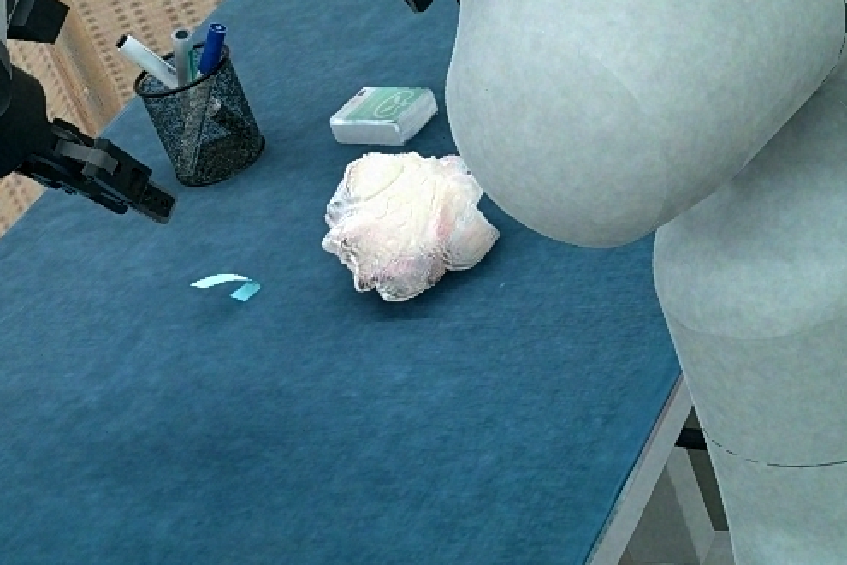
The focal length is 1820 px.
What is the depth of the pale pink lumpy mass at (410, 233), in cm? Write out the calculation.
Actual span: about 10.2 cm
Opposite edges: (368, 154), (436, 282)
Span in the image = sqrt((436 - 368)^2 + (282 - 154)^2) = 145 px
Depth = focal length * actual span / span in the image = 1820 * 10.2 / 145 = 128.0 cm
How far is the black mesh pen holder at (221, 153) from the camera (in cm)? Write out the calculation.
Actual span: about 8.1 cm
Opposite edges: (159, 135), (247, 101)
Span in the image = sqrt((247 - 159)^2 + (135 - 101)^2) = 94 px
Depth = focal length * actual span / span in the image = 1820 * 8.1 / 94 = 156.8 cm
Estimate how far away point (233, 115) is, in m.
1.589
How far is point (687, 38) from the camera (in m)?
0.615
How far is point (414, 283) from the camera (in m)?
1.247
